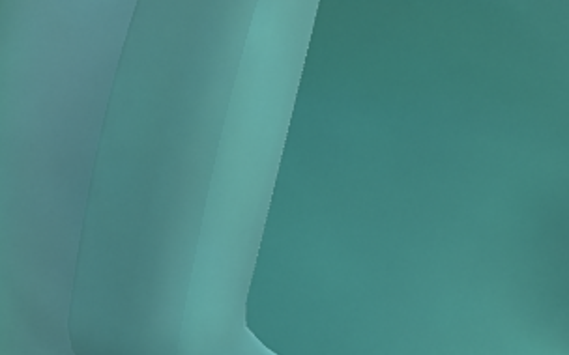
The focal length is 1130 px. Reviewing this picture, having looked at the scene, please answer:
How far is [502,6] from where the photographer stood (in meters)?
0.167

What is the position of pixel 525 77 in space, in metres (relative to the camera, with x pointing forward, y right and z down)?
(0.171, 0.036, -0.015)

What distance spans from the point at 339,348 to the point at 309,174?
3.1cm

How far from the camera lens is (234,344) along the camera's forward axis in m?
0.050

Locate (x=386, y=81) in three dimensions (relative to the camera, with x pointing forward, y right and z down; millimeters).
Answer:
(184, 16, -16)

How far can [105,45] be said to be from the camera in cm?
8.3

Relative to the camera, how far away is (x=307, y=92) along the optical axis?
0.193m

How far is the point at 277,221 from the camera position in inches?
7.79

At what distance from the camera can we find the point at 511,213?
17.7 cm

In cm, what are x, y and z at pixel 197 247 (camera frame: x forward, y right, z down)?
(4.9, -0.4, 0.3)

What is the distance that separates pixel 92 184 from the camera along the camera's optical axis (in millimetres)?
52

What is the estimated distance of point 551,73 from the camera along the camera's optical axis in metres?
0.169

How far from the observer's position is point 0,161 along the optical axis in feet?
0.288
